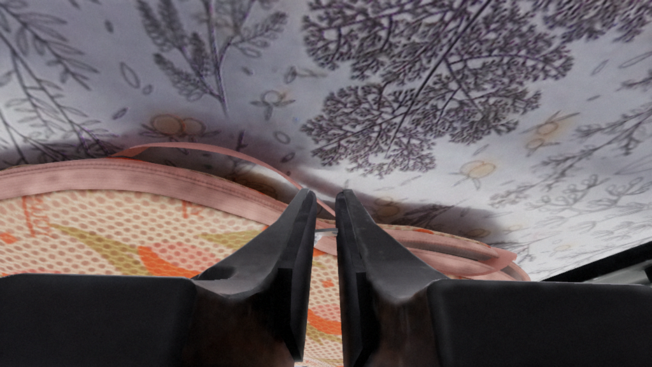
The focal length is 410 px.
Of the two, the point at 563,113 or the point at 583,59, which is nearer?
the point at 583,59

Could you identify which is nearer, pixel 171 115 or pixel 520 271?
pixel 171 115

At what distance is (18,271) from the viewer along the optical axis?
150 millimetres

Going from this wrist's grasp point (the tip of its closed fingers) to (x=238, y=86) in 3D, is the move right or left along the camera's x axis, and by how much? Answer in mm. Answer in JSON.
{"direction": "left", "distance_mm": 25}

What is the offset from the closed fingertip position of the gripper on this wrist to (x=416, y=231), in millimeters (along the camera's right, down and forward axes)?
(43, 22, 45)

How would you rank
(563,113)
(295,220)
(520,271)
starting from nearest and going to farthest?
(295,220) → (563,113) → (520,271)

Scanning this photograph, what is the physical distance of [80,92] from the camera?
118 mm

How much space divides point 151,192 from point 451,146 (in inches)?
4.24

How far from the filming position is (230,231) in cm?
15.2

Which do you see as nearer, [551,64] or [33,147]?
[551,64]

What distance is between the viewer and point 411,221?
0.21 metres

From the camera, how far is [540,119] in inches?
5.50

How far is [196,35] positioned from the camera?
0.10 meters

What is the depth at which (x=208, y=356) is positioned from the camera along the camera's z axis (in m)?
0.04

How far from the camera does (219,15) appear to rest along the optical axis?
0.324 feet

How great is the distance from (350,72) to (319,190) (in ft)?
0.22

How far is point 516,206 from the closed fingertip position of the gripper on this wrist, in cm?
10.8

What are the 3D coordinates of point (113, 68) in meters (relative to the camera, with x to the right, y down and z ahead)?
(-0.058, -0.031, 0.111)

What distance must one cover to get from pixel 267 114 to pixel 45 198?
78mm

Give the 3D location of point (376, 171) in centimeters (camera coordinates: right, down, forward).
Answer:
(2.0, -0.5, 16.4)

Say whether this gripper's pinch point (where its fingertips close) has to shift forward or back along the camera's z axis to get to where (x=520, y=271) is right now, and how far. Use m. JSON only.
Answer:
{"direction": "forward", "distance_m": 0.058}

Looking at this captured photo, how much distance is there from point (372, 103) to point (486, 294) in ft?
0.33

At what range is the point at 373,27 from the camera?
0.341 feet

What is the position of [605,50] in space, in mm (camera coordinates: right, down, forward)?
(79, -37, 114)

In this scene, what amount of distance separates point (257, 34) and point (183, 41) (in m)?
0.02

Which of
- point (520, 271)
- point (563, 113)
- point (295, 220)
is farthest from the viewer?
point (520, 271)

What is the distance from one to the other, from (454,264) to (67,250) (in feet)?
0.50
